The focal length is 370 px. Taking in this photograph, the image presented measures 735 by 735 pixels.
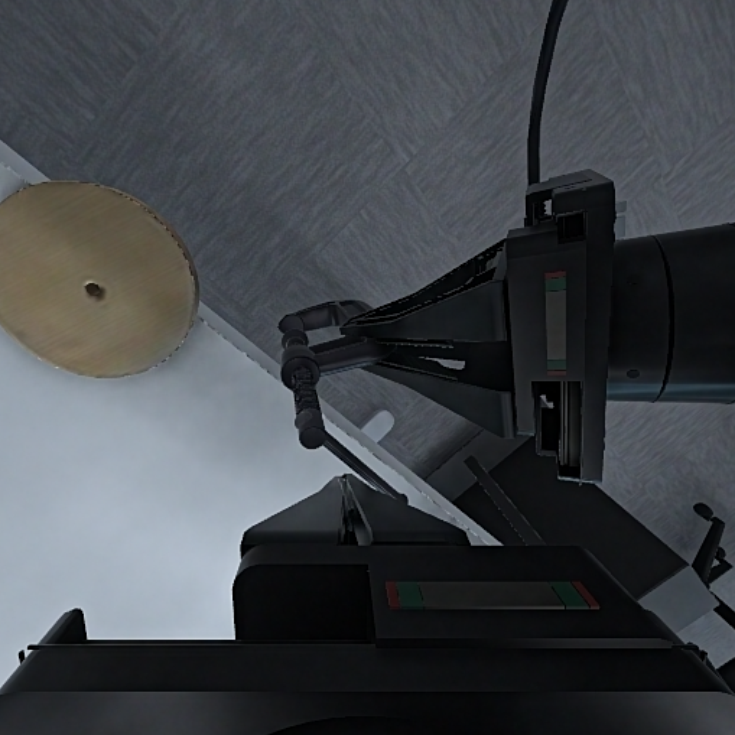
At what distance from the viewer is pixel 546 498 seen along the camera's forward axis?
1.023 meters

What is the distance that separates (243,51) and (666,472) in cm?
191.1

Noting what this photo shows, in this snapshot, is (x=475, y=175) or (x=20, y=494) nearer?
(x=20, y=494)

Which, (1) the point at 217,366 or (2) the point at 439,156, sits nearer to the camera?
(1) the point at 217,366

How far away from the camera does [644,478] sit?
1507mm

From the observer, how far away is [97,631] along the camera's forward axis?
0.252 metres

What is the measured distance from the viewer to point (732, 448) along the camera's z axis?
1.554m

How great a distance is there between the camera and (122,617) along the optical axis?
25.2 centimetres

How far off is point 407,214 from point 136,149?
606 mm

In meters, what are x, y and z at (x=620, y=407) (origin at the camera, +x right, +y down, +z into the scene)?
(0.842, 0.132, 1.325)

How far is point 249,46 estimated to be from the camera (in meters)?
0.687

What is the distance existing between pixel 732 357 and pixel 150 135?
0.933 m

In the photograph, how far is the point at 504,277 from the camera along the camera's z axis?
0.383 ft

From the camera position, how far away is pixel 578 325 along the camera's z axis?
0.113 meters

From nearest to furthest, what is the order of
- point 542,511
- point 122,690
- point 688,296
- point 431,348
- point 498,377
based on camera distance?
point 122,690, point 688,296, point 498,377, point 431,348, point 542,511

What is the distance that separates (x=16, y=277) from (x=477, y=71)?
98.0 centimetres

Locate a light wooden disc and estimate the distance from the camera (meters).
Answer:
(18, 256), 0.145 meters

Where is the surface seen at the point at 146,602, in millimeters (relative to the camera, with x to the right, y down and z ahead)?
(-161, 169, 253)
